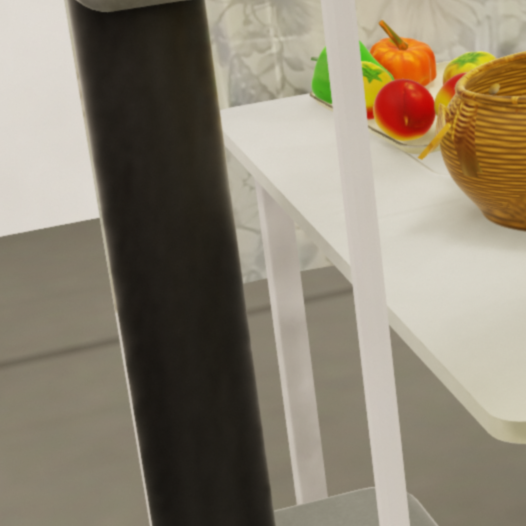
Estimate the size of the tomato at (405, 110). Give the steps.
True size ≈ 7.1 cm
Endpoints: (378, 92), (430, 127)
Size in pixels = √((430 - 378)² + (127 - 92)²) = 63 px
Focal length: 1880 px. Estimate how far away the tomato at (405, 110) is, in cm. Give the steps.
Distance from the camera = focal length × true size / size in pixels = 1880 × 7.1 / 63 = 211.9 cm
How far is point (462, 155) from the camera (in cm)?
180.7
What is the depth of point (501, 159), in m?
1.77
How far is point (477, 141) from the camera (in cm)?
178.9
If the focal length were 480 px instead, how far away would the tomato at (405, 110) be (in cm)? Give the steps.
Distance from the camera = focal length × true size / size in pixels = 480 × 7.1 / 63 = 54.1 cm
